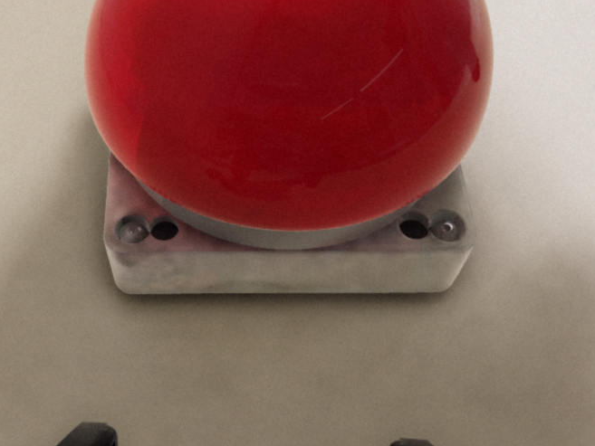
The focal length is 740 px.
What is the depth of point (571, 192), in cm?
19.8
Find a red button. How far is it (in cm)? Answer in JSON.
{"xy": [241, 98], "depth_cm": 13.3}
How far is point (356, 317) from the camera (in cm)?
18.1
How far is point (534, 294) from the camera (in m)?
0.183
